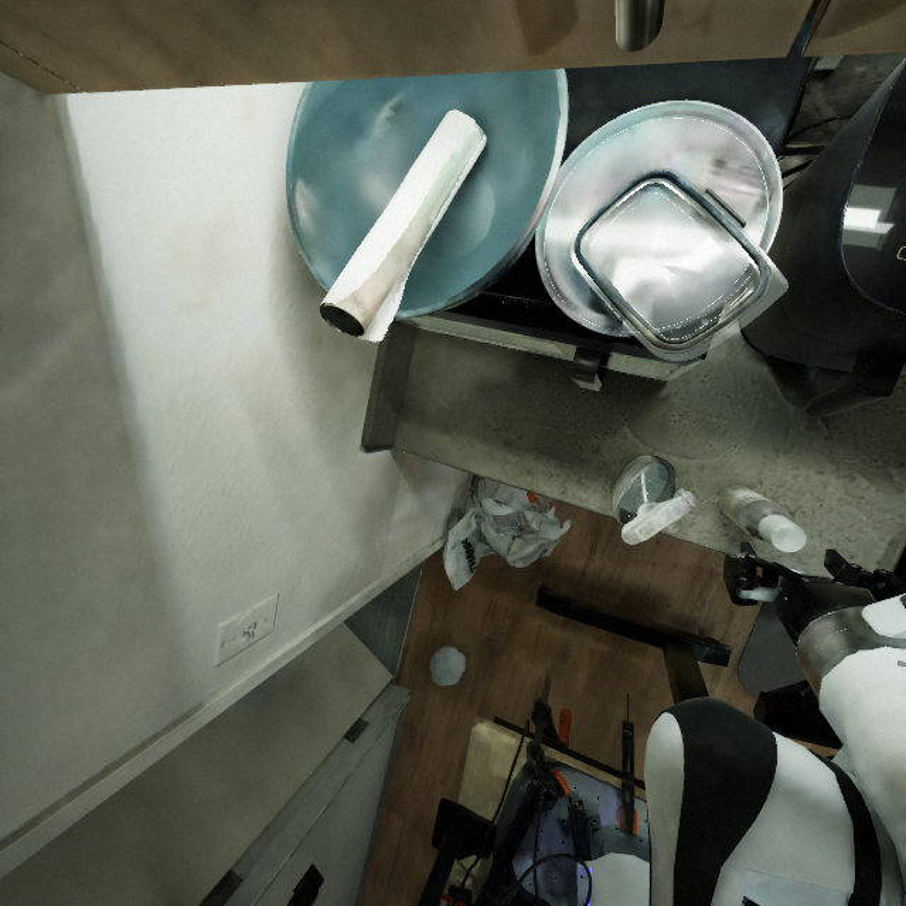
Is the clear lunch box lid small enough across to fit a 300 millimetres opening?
Yes
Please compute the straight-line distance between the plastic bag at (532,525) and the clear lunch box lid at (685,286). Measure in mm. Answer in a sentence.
Going straight from the plastic bag at (532,525) to the clear lunch box lid at (685,286) covers 989 millimetres.
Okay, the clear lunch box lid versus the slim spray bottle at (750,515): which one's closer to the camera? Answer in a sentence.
Measured from the camera, the closer of the clear lunch box lid and the slim spray bottle at (750,515) is the clear lunch box lid.
